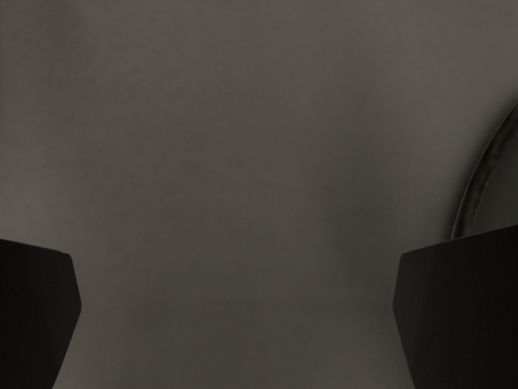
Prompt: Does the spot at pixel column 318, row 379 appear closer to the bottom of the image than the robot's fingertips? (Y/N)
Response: Y

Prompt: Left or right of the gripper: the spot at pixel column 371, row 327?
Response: right

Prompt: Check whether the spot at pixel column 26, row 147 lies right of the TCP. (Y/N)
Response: N

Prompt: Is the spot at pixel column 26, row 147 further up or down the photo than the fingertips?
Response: up

